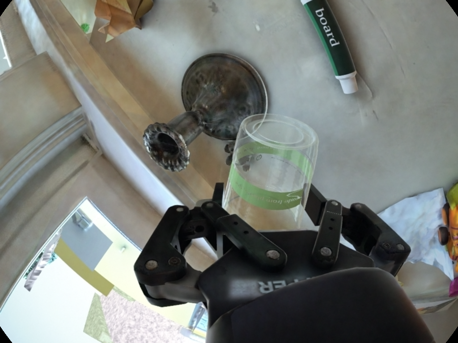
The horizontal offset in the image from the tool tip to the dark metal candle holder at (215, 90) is 4cm to the left.
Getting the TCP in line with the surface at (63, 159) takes 26cm to the left and 3cm up.
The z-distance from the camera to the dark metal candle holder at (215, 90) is 16cm.
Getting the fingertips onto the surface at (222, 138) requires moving 4cm to the left, 4cm up and 5cm forward.
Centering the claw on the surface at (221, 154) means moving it 4cm to the left and 2cm up.
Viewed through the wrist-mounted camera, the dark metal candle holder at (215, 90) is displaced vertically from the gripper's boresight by 9cm up.
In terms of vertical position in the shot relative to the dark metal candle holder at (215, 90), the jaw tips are further down.
